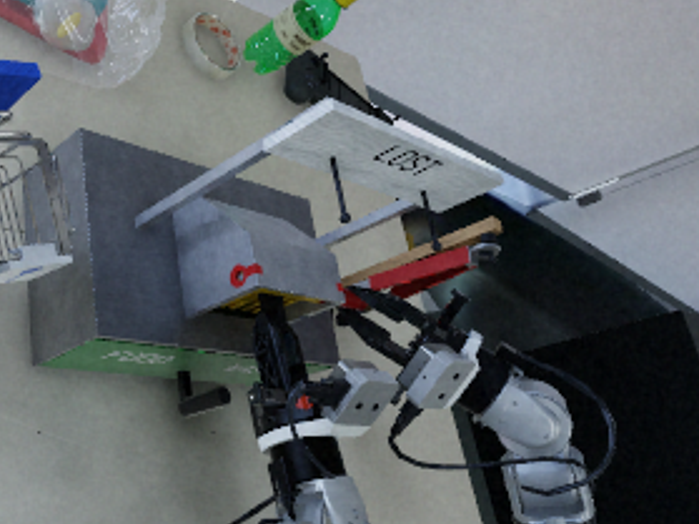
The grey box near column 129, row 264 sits 24.2 in from the camera.
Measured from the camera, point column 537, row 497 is 27.7 in away.
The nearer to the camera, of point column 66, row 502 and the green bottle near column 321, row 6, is point column 66, row 502.
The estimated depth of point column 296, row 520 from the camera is 22.9 in.
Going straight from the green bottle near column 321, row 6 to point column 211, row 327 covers 19.2 in.
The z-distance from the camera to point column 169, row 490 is 27.2 in.
